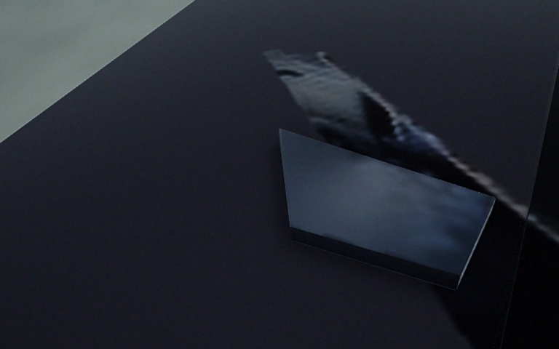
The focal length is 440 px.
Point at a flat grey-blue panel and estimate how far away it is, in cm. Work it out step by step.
Location: (372, 226)
Edges: (285, 184), (475, 245)
Size in the image = sqrt((475 - 285)**2 + (245 - 184)**2) = 200 px
Actual size ~ 5.6 cm
Distance = focal length * actual size / size in the image = 440 * 5.6 / 200 = 12.3 cm
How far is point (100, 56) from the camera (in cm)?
140.8
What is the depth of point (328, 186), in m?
0.14
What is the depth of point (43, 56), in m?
1.46
